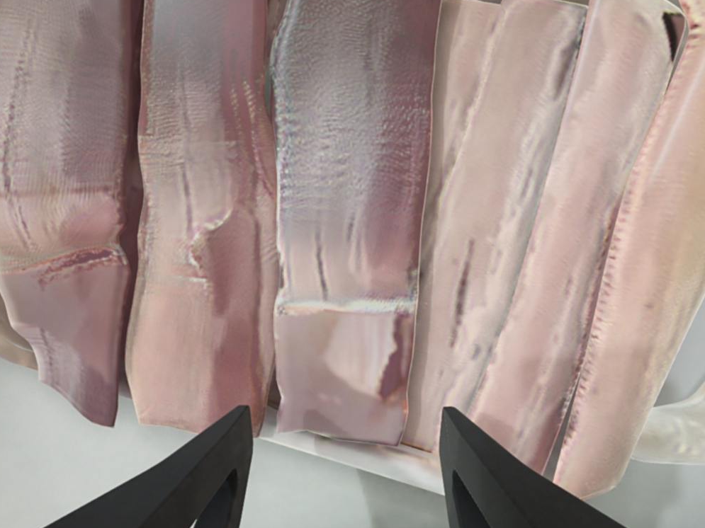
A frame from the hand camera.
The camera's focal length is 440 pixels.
Which of the pink bacon strip near column 196, row 165 and the spot at column 413, row 421 is at the greater distance from the camera? spot at column 413, row 421
I want to know how far the pink bacon strip near column 196, row 165 is from the spot at column 17, row 23. I need it in cm. A rough figure will do. 6
What's the z-distance of the spot at column 198, row 386 from the camera in cm? A rough figure will do. 14
Estimate how far the spot at column 455, row 339 lies from the spot at column 413, row 421 in the physical scene. I need it in cm. A rough figure will do. 3
How far back from the lens is the spot at column 198, row 449 in cm? A rough figure will do. 8
